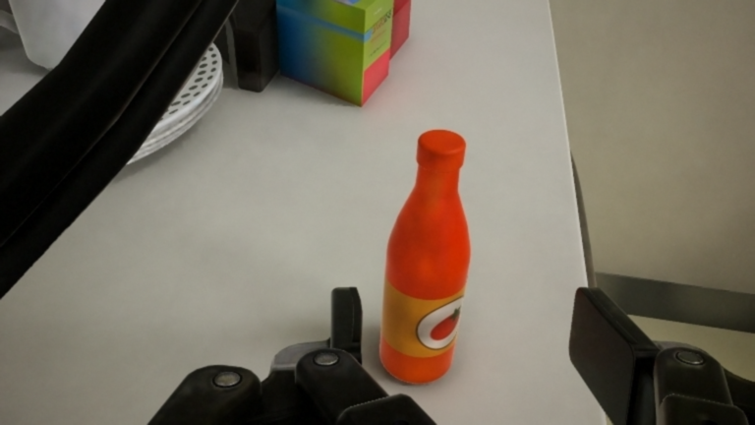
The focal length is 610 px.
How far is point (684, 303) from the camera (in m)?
1.45
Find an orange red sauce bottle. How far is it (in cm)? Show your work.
Location: (426, 231)
Edges: (386, 250), (469, 262)
Apparent span = sqrt((469 - 386)**2 + (262 - 250)**2) = 84 px
Physical span ~ 3.1 cm
Distance = focal length * physical span / apparent span = 610 * 3.1 / 84 = 22.5 cm
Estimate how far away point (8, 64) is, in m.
0.47
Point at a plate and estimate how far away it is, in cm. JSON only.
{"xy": [194, 111], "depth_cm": 39.6}
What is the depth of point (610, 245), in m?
1.40
